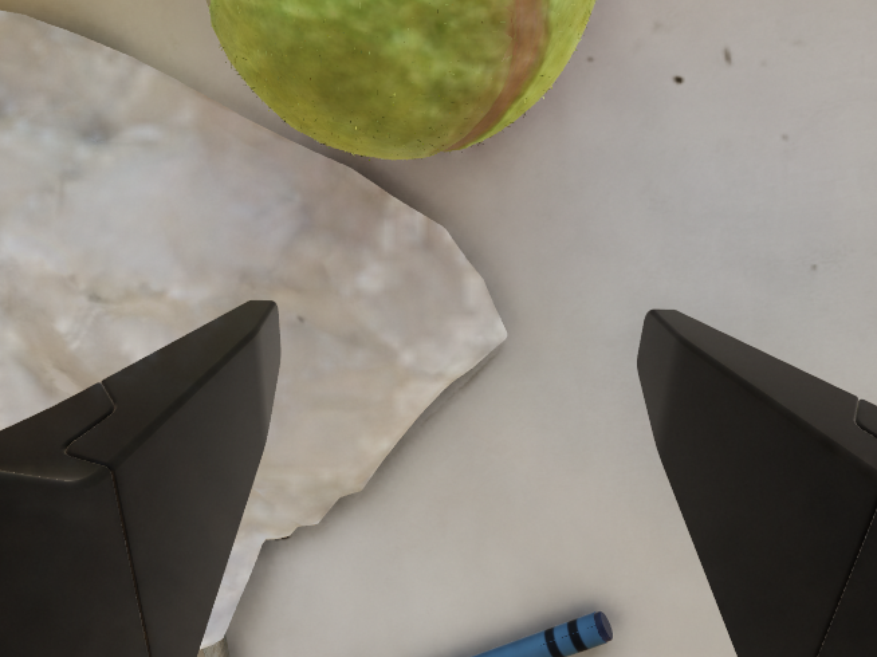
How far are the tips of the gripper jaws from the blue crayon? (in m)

about 0.123 metres

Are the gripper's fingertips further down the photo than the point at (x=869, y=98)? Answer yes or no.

yes

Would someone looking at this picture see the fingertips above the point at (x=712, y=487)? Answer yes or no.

yes

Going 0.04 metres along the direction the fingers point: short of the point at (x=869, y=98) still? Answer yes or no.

yes

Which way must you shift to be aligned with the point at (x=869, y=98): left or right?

right

